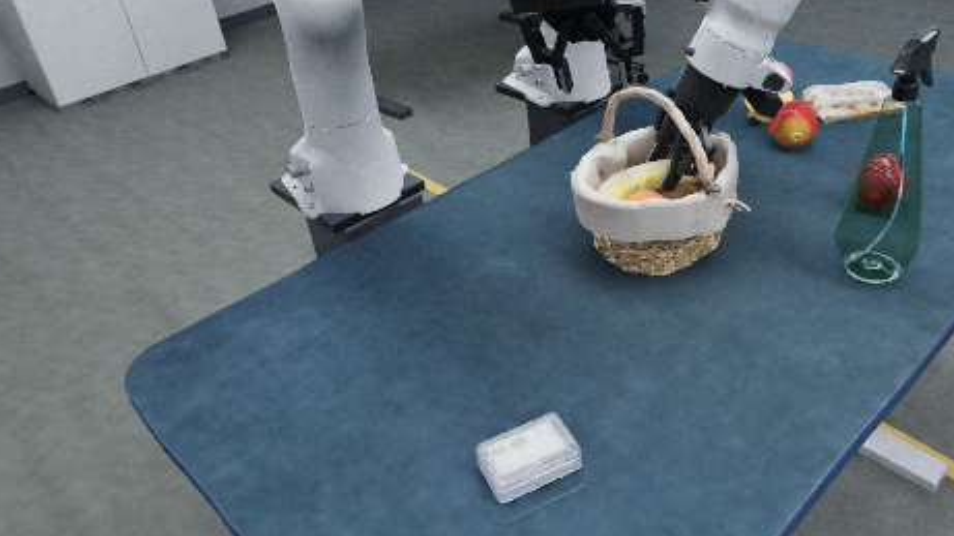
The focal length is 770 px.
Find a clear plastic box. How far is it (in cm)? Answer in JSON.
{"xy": [518, 470], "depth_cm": 72.6}
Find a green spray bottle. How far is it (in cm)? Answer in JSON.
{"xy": [870, 253], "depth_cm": 91.2}
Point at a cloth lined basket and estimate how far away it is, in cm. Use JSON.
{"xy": [686, 222], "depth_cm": 93.3}
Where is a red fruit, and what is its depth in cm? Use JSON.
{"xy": [789, 125], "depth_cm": 121.5}
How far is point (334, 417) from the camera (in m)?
0.837
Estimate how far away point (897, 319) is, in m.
0.890
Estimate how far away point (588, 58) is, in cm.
142.4
